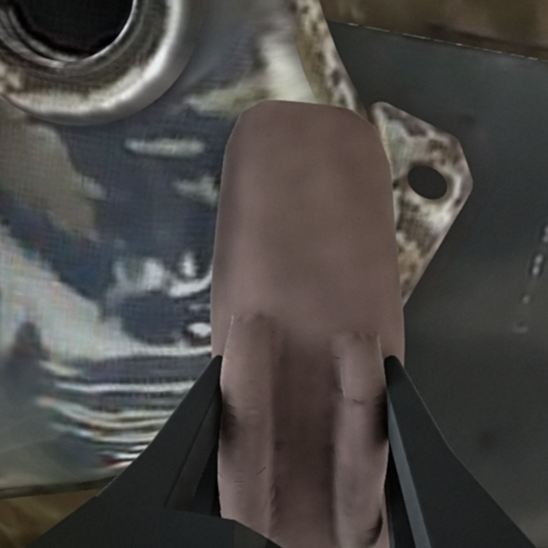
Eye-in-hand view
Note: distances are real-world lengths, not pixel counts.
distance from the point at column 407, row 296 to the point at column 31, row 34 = 0.145 m
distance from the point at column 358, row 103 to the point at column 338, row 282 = 0.101 m
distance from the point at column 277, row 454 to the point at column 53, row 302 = 0.085 m
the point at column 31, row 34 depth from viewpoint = 0.159 m
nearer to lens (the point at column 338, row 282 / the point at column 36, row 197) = The point at column 338, row 282
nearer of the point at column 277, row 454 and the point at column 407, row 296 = The point at column 277, row 454
